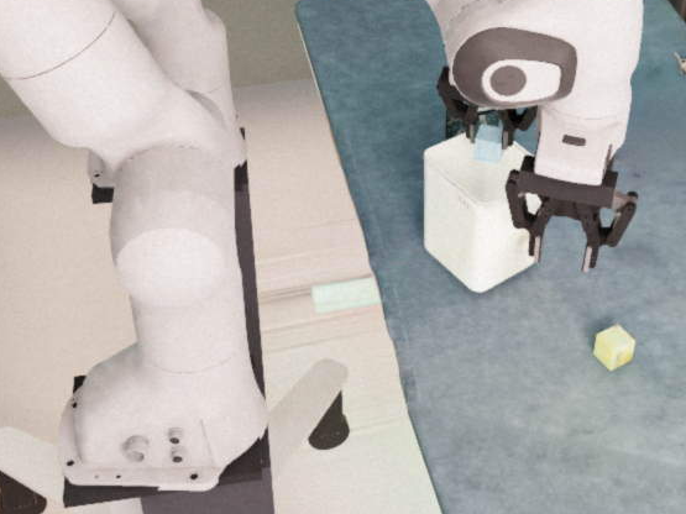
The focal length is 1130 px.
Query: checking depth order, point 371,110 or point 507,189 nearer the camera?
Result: Point 507,189
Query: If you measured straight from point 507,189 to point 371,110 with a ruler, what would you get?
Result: 2.3 feet
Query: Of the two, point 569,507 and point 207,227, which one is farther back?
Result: Point 569,507
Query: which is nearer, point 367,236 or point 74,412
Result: Point 74,412
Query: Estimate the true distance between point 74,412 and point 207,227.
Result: 1.4 feet
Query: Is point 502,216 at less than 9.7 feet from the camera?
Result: Yes
